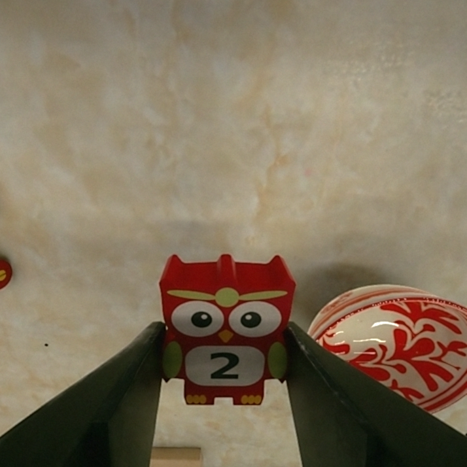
Pointing the fingers straight at the light wooden block @ (163, 463) calls for a shift of 7 cm to the left and 25 cm down.
The forward distance from the fingertips along the gripper's axis to the light wooden block @ (163, 463) is 18 cm.
